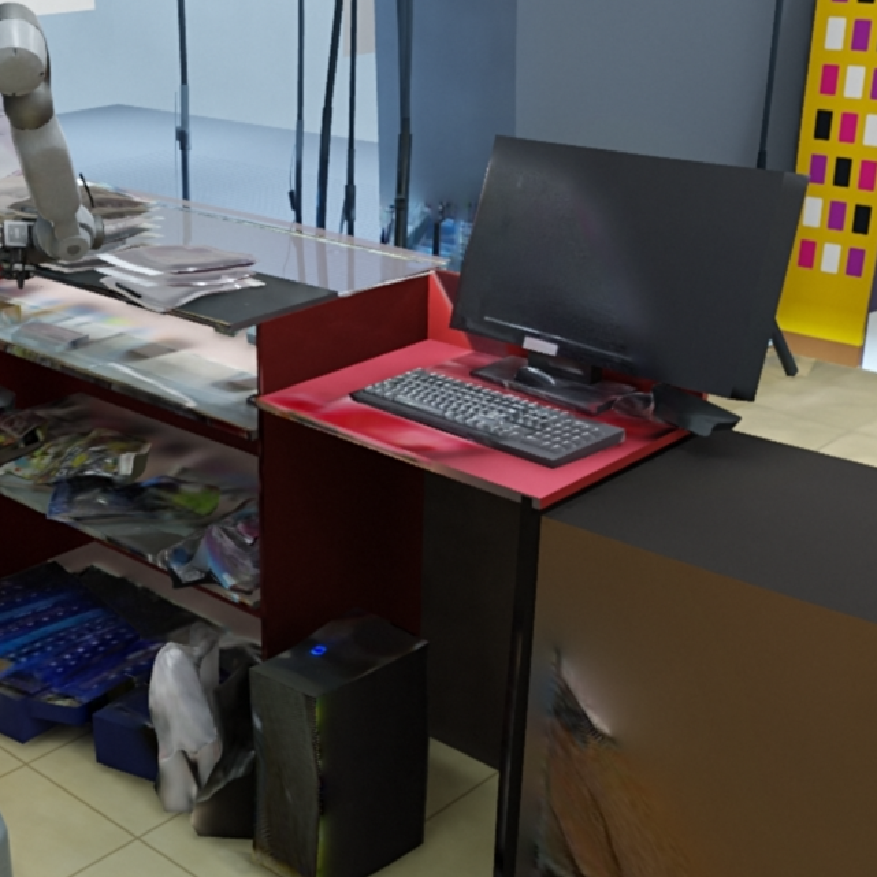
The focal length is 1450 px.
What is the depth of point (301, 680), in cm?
254.0
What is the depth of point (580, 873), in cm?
230.7
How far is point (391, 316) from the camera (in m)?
2.692
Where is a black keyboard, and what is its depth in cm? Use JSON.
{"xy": [512, 430], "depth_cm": 229.0}
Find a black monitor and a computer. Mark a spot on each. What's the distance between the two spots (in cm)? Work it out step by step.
Black monitor: pixel (549, 259), depth ≈ 247.5 cm
Computer: pixel (327, 720), depth ≈ 251.5 cm
Difference in the image plane ≈ 87.5 cm
Depth difference = 251.5 - 247.5 = 4.0 cm
Straight-line distance = √(difference in the image plane² + depth difference²) = √(87.5² + 4.0²) = 87.6 cm
